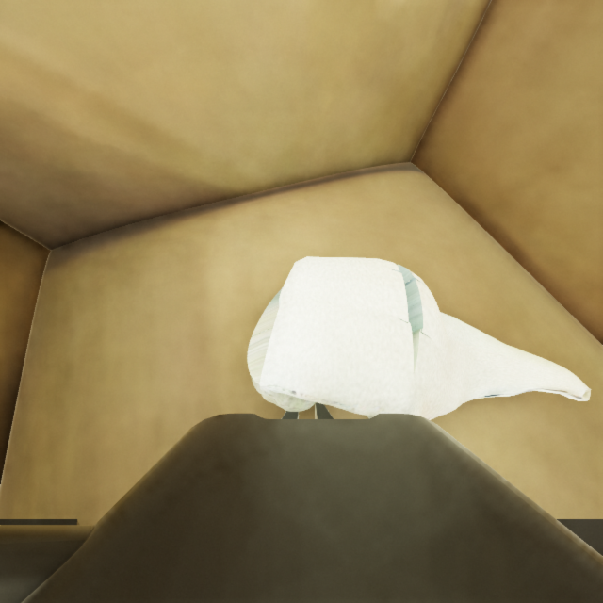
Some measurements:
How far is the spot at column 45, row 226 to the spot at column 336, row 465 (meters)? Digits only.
0.381
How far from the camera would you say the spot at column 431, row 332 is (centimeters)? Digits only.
10.6
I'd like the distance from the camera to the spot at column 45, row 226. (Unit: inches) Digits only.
9.3
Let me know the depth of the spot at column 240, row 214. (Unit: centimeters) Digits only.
25.3
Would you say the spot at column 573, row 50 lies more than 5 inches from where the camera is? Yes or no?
yes
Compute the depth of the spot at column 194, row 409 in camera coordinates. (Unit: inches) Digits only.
6.2
